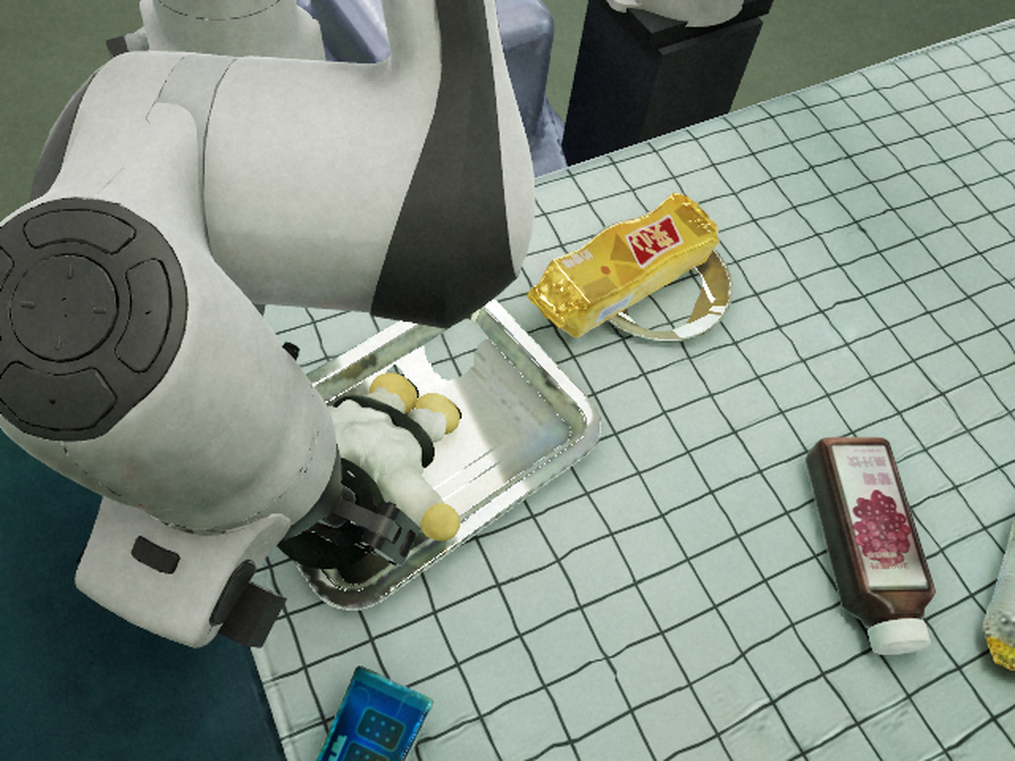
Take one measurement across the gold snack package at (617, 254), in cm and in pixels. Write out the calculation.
Actual span ~ 6.7 cm
Endpoints: (603, 230), (643, 297)
Span in pixels = sqrt((643 - 603)**2 + (297 - 230)**2) = 78 px
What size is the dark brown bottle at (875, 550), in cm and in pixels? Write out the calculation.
Actual span ~ 13.5 cm
Endpoints: (847, 437), (893, 619)
Span in pixels = sqrt((893 - 847)**2 + (619 - 437)**2) = 188 px
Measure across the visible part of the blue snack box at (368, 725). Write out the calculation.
Actual span ~ 5.1 cm
Endpoints: (336, 711), (415, 746)
Span in pixels = sqrt((415 - 336)**2 + (746 - 711)**2) = 86 px
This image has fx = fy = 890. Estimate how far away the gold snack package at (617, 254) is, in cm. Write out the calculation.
Depth = focal length * actual span / span in pixels = 890 * 6.7 / 78 = 76.4 cm
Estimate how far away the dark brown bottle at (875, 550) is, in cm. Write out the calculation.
Depth = focal length * actual span / span in pixels = 890 * 13.5 / 188 = 63.9 cm
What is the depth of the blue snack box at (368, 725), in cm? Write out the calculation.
Depth = focal length * actual span / span in pixels = 890 * 5.1 / 86 = 52.8 cm
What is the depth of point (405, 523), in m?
0.491
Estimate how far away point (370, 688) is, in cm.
53.2
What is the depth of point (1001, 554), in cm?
66.9
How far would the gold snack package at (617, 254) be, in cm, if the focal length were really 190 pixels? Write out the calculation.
Depth = focal length * actual span / span in pixels = 190 * 6.7 / 78 = 16.3 cm
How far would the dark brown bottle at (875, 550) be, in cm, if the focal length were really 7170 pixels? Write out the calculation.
Depth = focal length * actual span / span in pixels = 7170 * 13.5 / 188 = 514.9 cm
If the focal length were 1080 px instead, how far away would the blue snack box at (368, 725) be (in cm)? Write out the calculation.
Depth = focal length * actual span / span in pixels = 1080 * 5.1 / 86 = 64.0 cm
